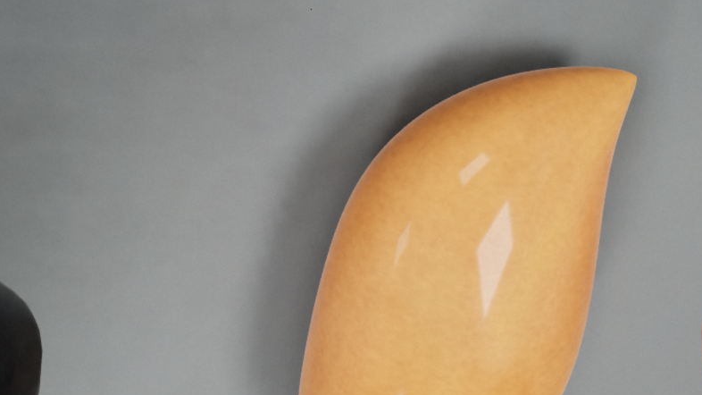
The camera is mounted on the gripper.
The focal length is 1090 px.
Between the orange mango at (391, 374) and the spot at pixel (698, 341), the one more in the foreground is the orange mango at (391, 374).
The spot at pixel (565, 314) is at a depth of 247 mm.
The spot at pixel (222, 2) lies at roughly 254 mm from the camera.
In camera coordinates, the spot at pixel (332, 167) has a depth of 276 mm.
Between the spot at pixel (639, 318) and the spot at pixel (434, 367), the nearer to the camera turns out to be the spot at pixel (434, 367).
Relative to the camera, the spot at pixel (622, 189) sits at a depth of 290 mm.
